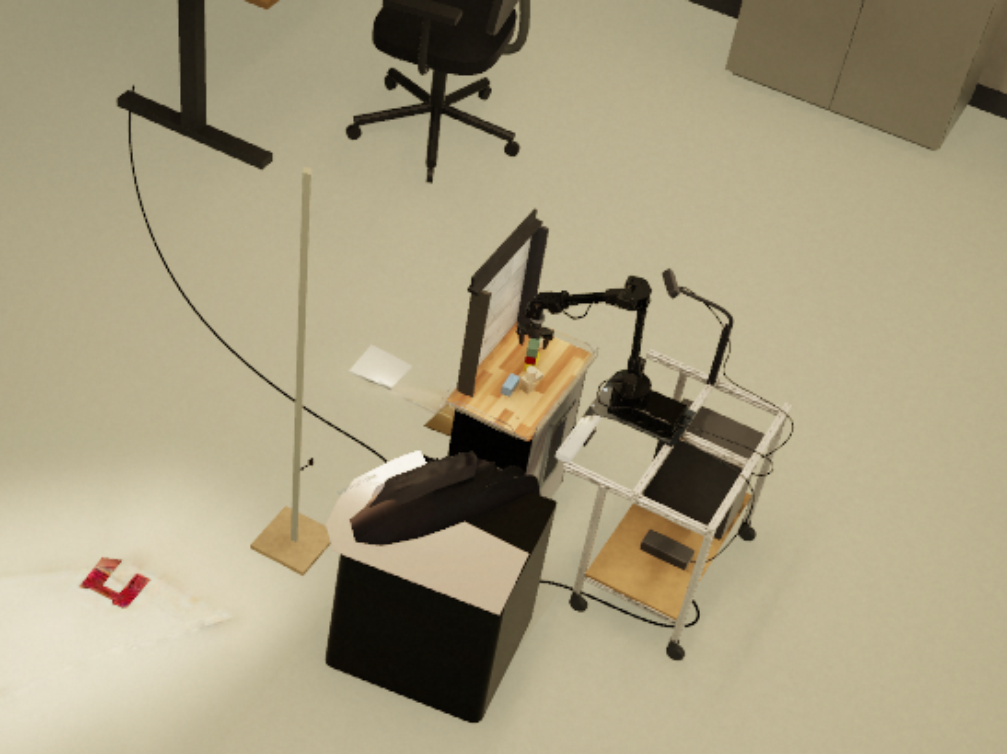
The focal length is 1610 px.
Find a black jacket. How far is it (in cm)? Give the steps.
Pixel: (470, 480)
Endpoints: (351, 526), (515, 466)
Size in pixels = sqrt((515 - 351)**2 + (526 - 466)**2) = 175 px
True size ~ 46.5 cm
Distance = focal length * true size / size in pixels = 1610 * 46.5 / 175 = 427.8 cm
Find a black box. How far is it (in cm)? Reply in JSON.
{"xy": [389, 600], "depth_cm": 401.2}
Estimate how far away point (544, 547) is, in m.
4.192
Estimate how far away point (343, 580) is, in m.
4.032
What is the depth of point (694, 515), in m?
4.509
